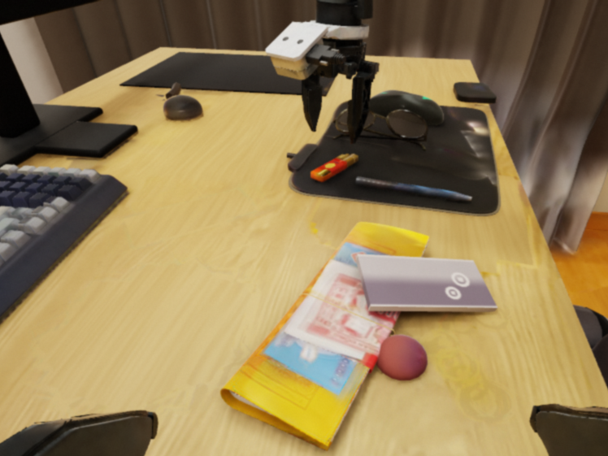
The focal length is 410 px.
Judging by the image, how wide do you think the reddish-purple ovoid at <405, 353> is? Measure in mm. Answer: 35 millimeters
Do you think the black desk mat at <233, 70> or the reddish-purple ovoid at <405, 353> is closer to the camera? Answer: the reddish-purple ovoid
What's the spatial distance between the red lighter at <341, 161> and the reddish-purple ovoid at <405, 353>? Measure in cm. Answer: 31.4 centimeters
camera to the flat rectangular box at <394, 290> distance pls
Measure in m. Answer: 0.335 meters
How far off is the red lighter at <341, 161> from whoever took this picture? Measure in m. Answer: 0.539 meters
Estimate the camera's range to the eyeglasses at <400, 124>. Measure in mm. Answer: 593 millimeters
